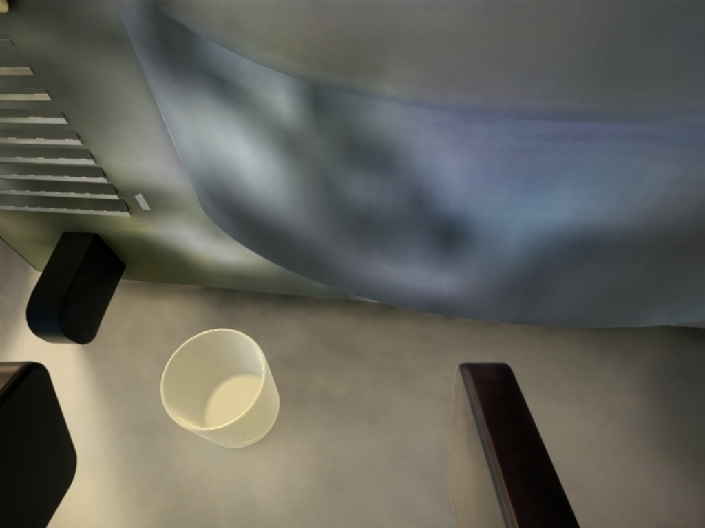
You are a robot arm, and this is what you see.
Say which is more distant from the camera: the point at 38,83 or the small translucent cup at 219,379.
small translucent cup at 219,379
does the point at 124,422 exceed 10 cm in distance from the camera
Yep
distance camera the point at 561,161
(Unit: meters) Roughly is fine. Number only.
0.10
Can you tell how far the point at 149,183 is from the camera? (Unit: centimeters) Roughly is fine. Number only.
17
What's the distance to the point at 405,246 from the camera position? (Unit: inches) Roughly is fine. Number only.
5
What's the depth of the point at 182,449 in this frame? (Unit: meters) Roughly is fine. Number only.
0.22
